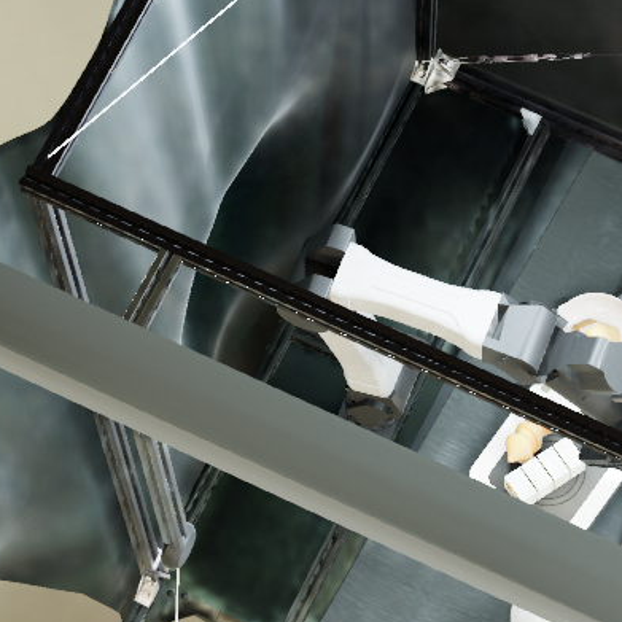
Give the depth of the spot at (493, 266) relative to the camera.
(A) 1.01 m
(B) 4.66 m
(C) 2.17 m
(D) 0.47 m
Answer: (B)
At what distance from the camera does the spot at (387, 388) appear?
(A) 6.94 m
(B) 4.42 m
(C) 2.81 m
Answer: (B)
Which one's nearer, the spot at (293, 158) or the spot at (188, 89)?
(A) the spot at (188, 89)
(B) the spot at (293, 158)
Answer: (A)
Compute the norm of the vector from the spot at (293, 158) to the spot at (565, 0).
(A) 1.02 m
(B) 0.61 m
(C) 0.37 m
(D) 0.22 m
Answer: (C)
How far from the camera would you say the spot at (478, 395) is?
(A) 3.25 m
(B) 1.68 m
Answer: (A)
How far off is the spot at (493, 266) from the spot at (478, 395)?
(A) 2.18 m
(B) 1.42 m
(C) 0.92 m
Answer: (B)
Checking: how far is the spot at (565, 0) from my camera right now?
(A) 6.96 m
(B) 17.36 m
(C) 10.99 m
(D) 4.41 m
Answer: (D)
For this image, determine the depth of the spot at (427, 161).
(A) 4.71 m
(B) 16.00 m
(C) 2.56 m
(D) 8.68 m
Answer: (A)
